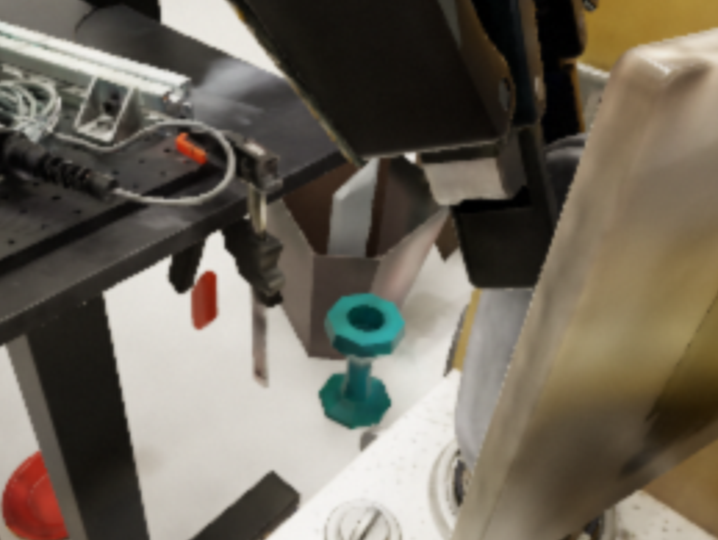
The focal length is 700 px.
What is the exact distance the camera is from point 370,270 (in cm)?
123.0

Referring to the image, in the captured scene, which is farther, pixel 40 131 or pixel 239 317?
pixel 239 317

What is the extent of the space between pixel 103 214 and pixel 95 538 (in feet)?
1.364

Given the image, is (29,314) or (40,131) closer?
(29,314)

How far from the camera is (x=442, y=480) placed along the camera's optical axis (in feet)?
1.660

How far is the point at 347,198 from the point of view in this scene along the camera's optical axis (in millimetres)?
1165

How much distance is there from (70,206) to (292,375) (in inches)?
35.08

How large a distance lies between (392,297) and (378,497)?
892 millimetres

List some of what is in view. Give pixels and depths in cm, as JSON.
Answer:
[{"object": "teal spool-shaped stand", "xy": [361, 397], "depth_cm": 126.4}, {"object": "flat grey sheet", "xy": [345, 209], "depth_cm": 117.7}]

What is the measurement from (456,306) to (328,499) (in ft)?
3.537

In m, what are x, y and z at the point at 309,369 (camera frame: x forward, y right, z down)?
(1.356, -0.100, 0.196)

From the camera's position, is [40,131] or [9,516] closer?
[40,131]

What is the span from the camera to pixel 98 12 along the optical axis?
0.811 metres

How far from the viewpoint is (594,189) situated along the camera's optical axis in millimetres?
111

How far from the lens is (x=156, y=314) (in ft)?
4.705

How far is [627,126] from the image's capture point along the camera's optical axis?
10.3 cm

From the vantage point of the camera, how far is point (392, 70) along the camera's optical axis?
10.5cm

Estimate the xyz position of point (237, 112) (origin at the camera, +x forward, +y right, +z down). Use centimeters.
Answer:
(64.9, -11.5, -14.7)
